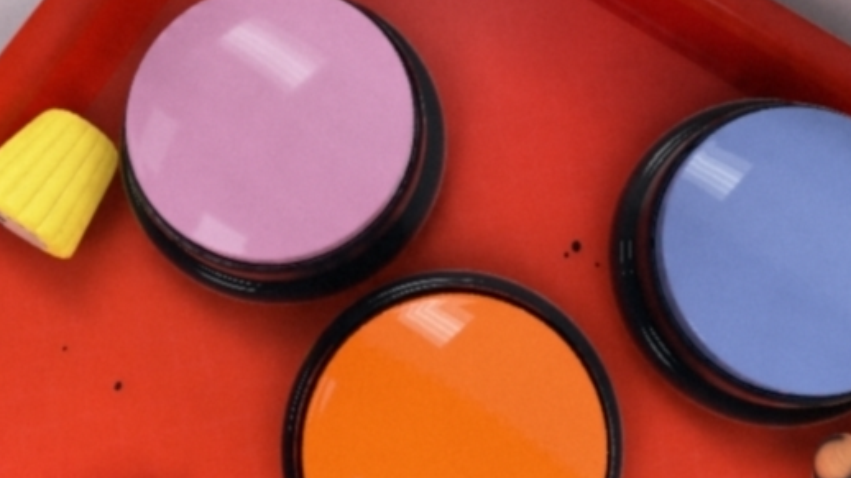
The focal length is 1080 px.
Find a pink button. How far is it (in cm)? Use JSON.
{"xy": [299, 201], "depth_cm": 25.8}
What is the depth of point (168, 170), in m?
0.26
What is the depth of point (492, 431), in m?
0.24
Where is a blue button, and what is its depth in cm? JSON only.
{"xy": [748, 234], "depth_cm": 25.8}
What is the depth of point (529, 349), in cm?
25.2
